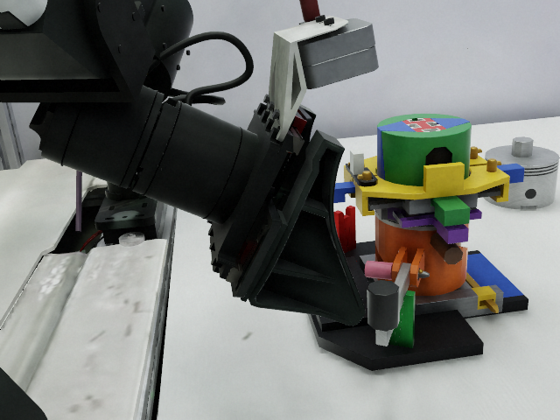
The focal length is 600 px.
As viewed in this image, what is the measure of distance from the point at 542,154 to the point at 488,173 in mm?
288

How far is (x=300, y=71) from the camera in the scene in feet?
0.989

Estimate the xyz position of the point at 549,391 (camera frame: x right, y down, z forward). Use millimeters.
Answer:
(192, 130, 433)

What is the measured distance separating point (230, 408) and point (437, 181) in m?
0.230

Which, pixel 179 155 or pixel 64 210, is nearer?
pixel 179 155

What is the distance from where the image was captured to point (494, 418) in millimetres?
411

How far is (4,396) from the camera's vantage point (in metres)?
0.210

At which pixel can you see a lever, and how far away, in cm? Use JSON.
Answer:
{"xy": [382, 300], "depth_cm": 39.3}

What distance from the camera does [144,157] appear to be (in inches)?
12.33

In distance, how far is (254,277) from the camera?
1.068ft

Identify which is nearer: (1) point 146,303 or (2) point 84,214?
(1) point 146,303

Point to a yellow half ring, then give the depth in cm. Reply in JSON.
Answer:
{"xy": [437, 187], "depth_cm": 46.7}

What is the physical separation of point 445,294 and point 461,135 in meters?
0.139

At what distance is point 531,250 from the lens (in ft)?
2.073

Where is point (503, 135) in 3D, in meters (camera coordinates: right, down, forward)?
(0.377, -0.126, 1.020)

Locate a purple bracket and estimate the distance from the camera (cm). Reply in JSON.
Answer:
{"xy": [450, 235], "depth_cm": 45.4}

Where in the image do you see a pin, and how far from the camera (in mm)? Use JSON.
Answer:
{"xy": [384, 273], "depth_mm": 487}

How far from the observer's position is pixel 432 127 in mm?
494

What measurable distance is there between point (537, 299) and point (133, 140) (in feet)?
1.324

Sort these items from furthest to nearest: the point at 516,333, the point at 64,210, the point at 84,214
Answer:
the point at 84,214
the point at 64,210
the point at 516,333

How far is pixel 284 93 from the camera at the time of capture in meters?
0.307
